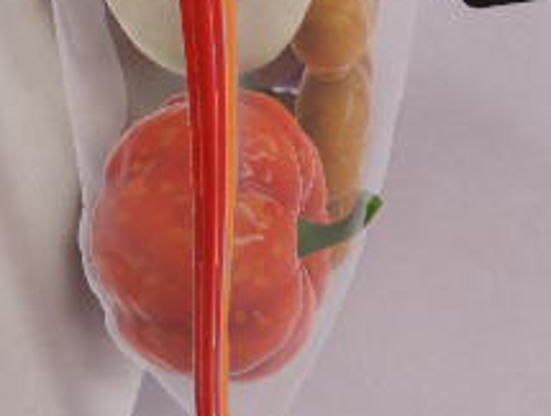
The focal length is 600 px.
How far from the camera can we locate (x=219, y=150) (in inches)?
3.02

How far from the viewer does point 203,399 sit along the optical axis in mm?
104

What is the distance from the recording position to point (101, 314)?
0.519ft

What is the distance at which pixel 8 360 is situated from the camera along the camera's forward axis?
11.2 centimetres

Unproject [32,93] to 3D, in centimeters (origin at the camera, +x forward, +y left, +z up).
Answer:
(11.4, 5.0, 2.3)

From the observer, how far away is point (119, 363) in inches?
6.81

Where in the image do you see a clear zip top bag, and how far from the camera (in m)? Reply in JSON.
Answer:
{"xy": [175, 3], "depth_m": 0.076}

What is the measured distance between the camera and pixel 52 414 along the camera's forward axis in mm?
132

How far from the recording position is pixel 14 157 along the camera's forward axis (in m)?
0.110

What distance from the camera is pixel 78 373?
145mm
